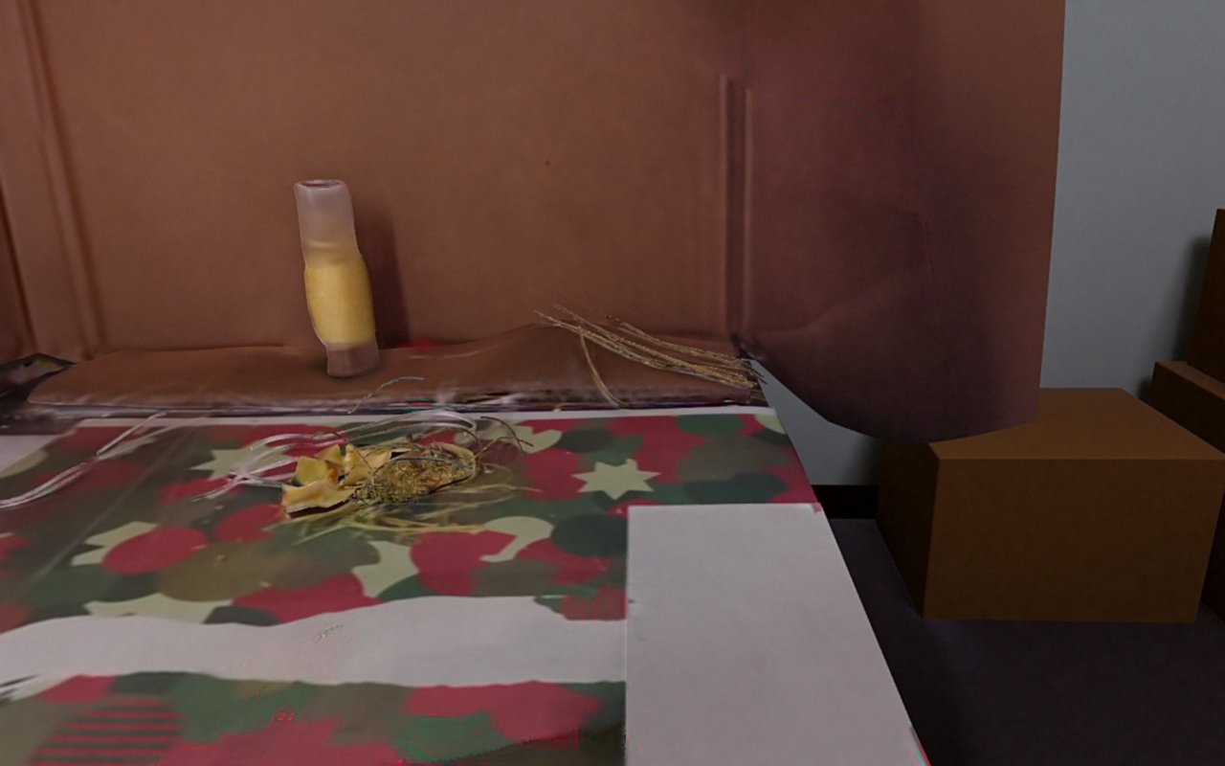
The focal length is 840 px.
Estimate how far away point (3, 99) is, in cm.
53.8
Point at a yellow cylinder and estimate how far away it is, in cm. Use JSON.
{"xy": [348, 341], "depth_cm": 52.4}
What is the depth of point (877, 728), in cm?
24.0
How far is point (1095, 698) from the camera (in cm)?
133.1
